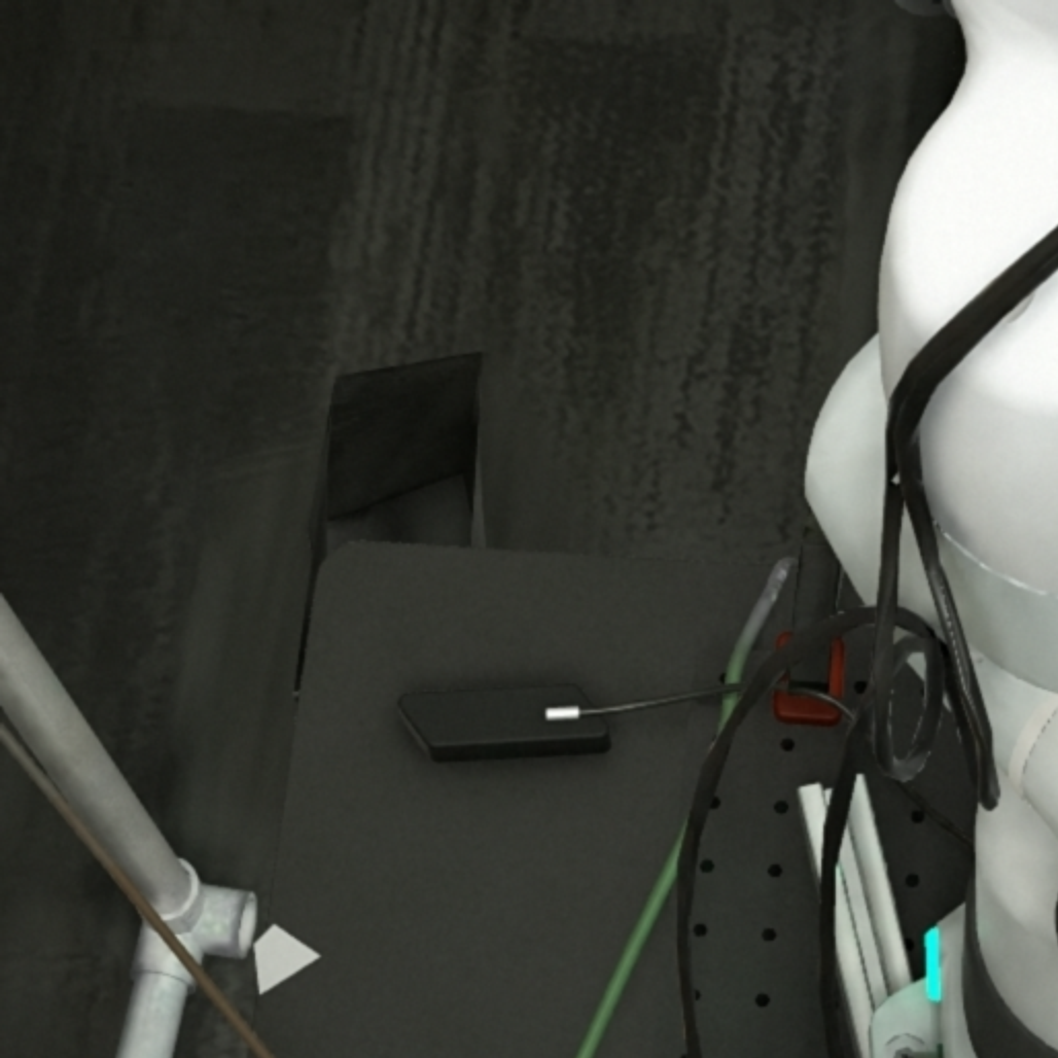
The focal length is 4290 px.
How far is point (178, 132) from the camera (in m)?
2.810
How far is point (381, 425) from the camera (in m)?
2.524
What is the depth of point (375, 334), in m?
2.736
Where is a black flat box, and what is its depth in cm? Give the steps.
Position in the image: (505, 735)
Endpoints: (407, 728), (603, 717)
Size in the image = √((603 − 407)² + (728 − 717)²) = 196 px
Real size ≈ 7.4 cm
Distance = focal length × real size ÷ size in the image = 4290 × 7.4 ÷ 196 = 162.0 cm
